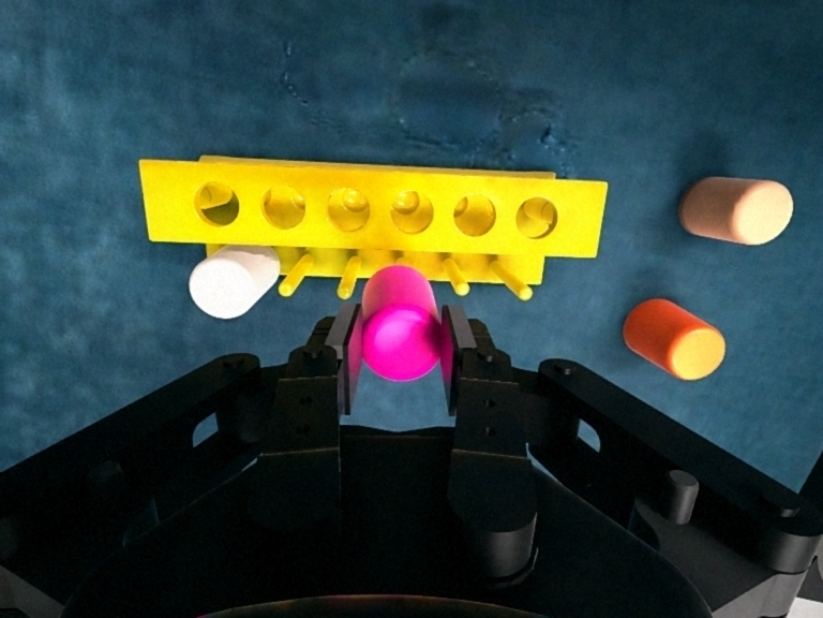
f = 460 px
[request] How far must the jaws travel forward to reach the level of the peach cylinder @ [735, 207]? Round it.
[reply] 13 centimeters
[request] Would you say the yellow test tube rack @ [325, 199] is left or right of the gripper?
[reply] Left
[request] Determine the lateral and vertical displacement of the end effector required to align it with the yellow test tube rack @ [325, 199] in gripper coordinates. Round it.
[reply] 4 centimeters to the left, then 4 centimeters up
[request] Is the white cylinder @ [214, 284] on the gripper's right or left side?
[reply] Left
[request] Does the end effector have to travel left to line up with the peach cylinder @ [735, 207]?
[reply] No
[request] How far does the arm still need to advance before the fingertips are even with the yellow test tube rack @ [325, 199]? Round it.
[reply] 9 centimeters
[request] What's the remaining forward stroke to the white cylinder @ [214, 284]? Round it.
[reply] 8 centimeters
